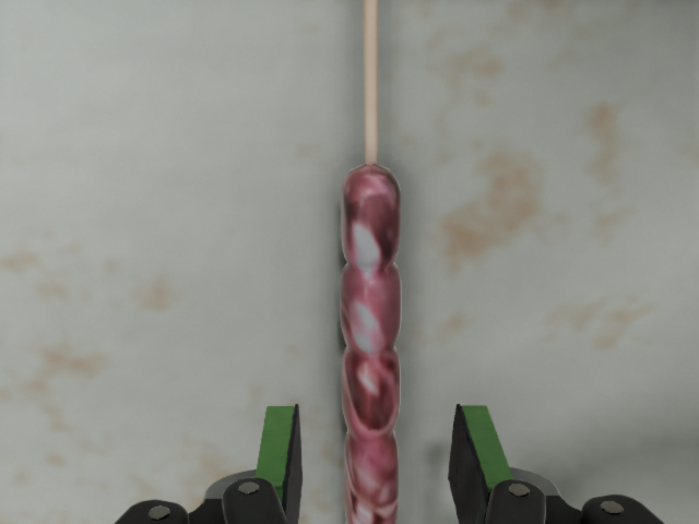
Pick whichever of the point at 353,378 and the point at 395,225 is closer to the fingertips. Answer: the point at 353,378
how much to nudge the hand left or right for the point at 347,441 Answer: left: 0.8 cm
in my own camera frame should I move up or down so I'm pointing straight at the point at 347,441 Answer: down
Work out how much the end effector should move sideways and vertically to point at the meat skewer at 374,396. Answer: left: 0.0 cm; up: 0.4 cm
